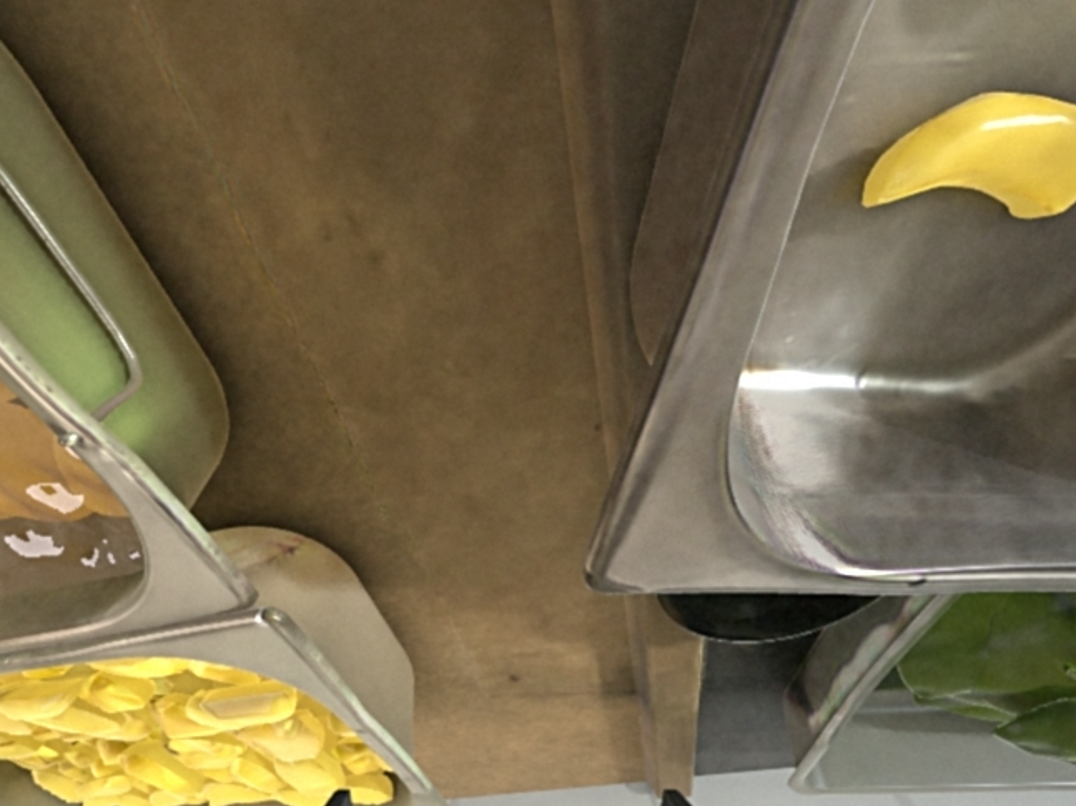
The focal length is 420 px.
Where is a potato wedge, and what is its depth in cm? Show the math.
Location: (230, 703)
Edge pixels: (201, 701), (295, 701)
Span in pixels = 295 - 201 = 94 px
Actual span ≈ 5.1 cm
Distance = focal length · actual span / span in pixels = 420 · 5.1 / 94 = 22.8 cm
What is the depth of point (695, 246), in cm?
7.3
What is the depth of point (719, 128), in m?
0.09
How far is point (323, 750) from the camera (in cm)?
29.6
